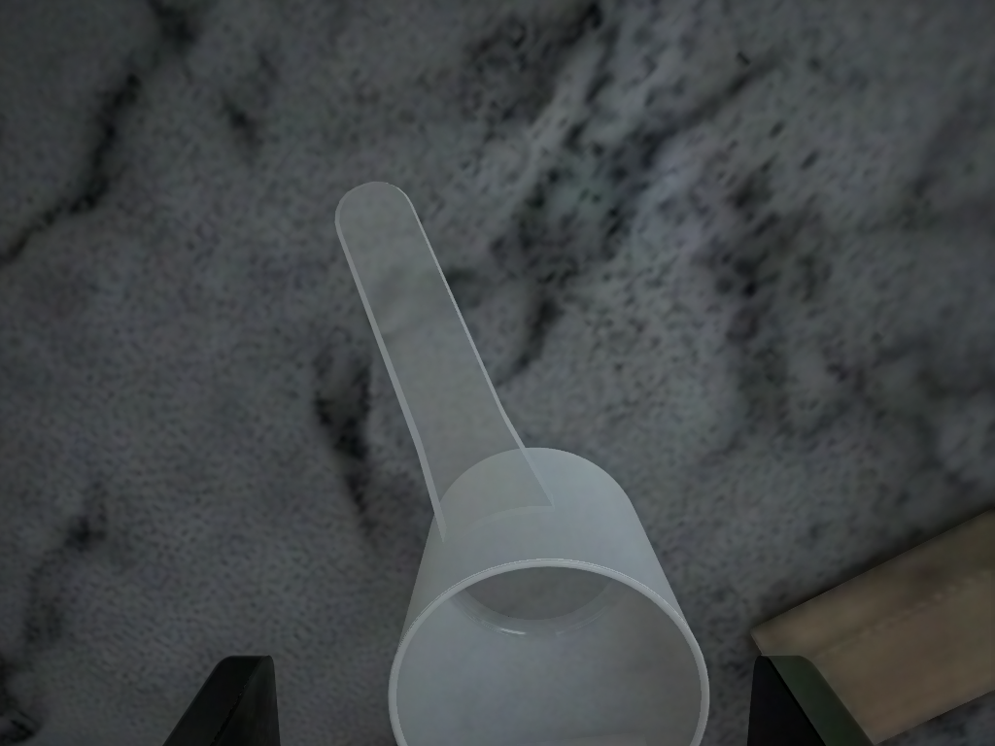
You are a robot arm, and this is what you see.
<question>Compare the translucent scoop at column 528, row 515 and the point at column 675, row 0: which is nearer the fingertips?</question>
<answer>The translucent scoop.</answer>
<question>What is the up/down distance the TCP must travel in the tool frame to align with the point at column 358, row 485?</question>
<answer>Up 1.5 centimetres.</answer>
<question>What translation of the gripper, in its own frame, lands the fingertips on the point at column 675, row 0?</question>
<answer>Right 2.9 centimetres, up 10.7 centimetres and forward 3.9 centimetres.</answer>
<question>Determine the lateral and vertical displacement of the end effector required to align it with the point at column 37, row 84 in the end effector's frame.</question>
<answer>Left 8.8 centimetres and up 9.4 centimetres.</answer>
